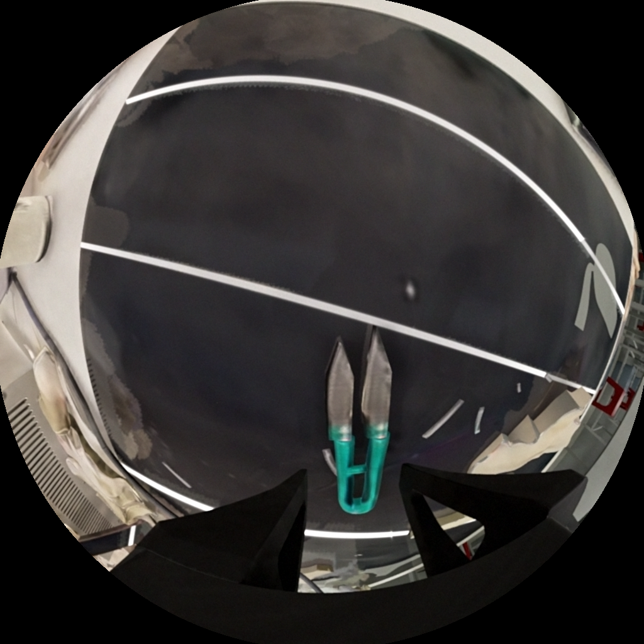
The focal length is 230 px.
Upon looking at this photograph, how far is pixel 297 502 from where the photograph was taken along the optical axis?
53mm

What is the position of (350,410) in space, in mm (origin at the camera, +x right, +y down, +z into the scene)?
(11, 33, 79)

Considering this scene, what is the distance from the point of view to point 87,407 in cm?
9.6

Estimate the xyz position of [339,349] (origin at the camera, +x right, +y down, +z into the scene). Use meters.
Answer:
(0.006, 0.009, 0.072)

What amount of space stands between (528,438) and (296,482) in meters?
0.134

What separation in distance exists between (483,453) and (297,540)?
0.114 meters

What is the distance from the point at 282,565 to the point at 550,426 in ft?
0.527

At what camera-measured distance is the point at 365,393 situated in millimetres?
76

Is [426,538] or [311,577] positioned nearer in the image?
[426,538]

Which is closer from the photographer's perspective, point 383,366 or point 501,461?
point 383,366

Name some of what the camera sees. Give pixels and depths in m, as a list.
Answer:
- dark grey cable (102, 441): 0.097 m
- teal thread snips (376, 375): 0.073 m

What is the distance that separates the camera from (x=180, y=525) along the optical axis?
0.022m

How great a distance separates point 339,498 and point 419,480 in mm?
52

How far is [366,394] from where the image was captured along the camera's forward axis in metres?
0.076

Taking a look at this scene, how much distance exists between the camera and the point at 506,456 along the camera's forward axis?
91 mm

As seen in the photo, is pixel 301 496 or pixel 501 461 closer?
pixel 301 496

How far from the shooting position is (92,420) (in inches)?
3.78

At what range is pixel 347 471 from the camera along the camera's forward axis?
0.280 ft
